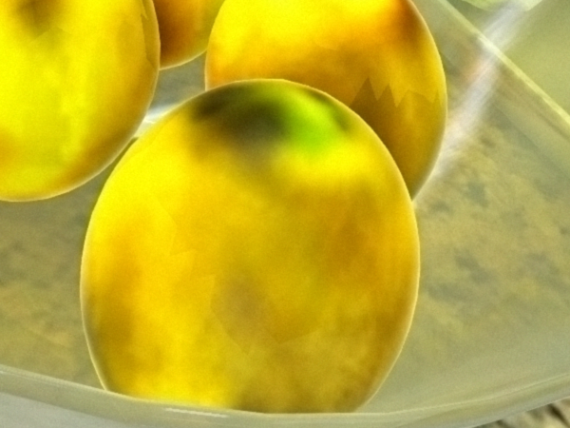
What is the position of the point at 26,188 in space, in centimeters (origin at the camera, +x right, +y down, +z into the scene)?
(-6.2, -0.6, 21.0)

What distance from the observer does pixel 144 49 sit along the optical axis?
0.695 feet

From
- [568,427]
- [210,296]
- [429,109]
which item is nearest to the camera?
[210,296]

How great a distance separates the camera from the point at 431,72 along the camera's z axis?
0.227 m

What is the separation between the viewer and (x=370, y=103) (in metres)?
0.217

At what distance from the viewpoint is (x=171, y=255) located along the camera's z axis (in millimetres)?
166

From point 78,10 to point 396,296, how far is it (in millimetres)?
93

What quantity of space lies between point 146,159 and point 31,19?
1.68 inches

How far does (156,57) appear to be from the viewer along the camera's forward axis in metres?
0.221

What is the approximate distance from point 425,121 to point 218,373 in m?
0.096

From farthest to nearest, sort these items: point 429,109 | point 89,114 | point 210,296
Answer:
point 429,109 → point 89,114 → point 210,296

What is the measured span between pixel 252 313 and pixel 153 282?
0.066 feet

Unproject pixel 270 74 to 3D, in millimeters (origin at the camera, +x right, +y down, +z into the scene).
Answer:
(-4, -35, 217)

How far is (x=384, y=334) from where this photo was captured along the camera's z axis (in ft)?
0.575

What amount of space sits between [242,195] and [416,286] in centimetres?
4.4

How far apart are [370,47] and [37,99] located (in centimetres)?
8.0

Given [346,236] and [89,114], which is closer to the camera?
[346,236]

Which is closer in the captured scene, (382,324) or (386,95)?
(382,324)

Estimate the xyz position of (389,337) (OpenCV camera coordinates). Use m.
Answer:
(0.021, 0.025, 0.177)

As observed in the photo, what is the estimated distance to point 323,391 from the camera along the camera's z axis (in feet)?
0.563

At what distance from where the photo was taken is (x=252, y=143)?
0.170m

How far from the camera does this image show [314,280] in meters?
0.165
